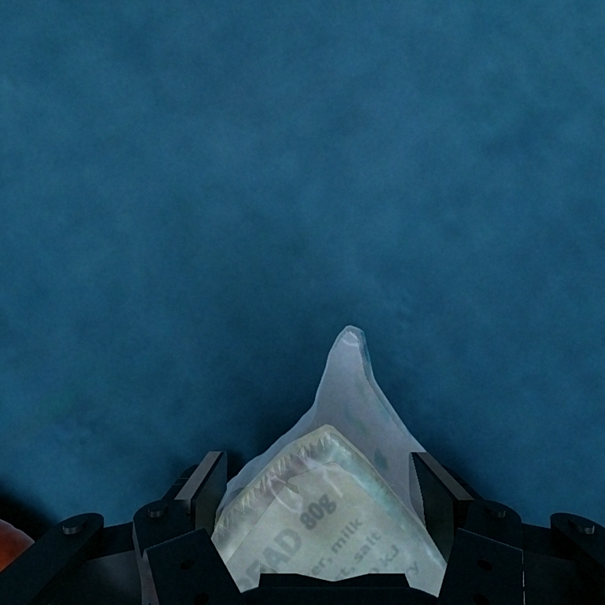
Looking at this photo, what's the depth of the surface at (403, 266)?
Answer:
~148 millimetres
What depth would a depth sensor at the camera report for the surface at (118, 92)?
Answer:
~153 millimetres
360 millimetres — is the surface at (194, 86) closer than that to the camera? Yes or no?
Answer:
Yes
For the log: distance between the surface at (403, 266) and the surface at (305, 60)?
Answer:
~117 millimetres
Now find how far the surface at (396, 114) is from the surface at (30, 6).
Answer:
~196 millimetres
Distance of the surface at (194, 86) relative to the surface at (432, 3)?
Answer:
~130 millimetres
Please tell me the depth of the surface at (30, 6) as seen from the camera.
Answer:
~155 millimetres
